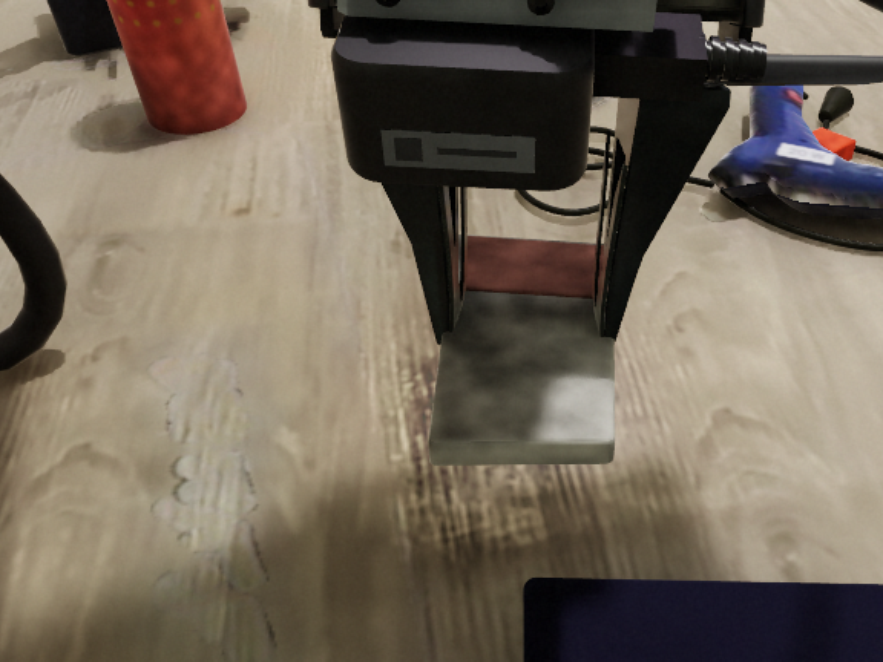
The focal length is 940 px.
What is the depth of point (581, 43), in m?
0.152
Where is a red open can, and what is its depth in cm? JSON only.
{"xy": [166, 34], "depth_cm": 51.6}
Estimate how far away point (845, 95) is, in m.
0.573
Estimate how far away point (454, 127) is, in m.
0.152
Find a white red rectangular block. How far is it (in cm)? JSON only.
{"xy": [518, 391], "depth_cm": 23.8}
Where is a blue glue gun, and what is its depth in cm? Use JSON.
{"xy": [823, 178], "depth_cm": 48.1}
